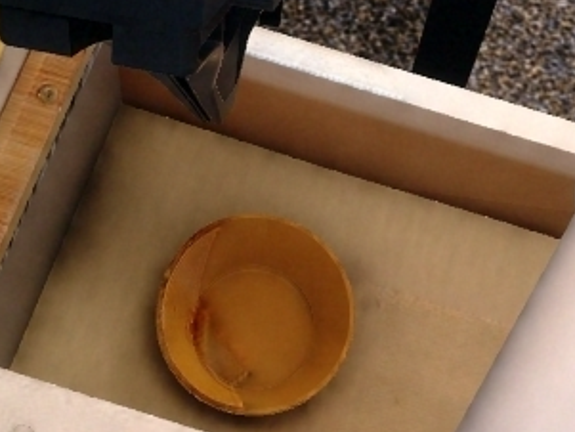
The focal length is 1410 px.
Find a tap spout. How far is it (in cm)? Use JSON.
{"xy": [560, 396], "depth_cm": 23.7}
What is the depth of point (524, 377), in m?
0.240
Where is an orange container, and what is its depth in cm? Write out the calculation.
Pixel: (260, 331)
Endpoints: (255, 214), (255, 414)
Size in pixels = 414 − 214 = 200 px
Physical size ≈ 8.0 cm
Depth = focal length × physical size ÷ size in pixels = 1410 × 8.0 ÷ 200 = 56.4 cm
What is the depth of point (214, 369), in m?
0.570
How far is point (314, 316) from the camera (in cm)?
58.3
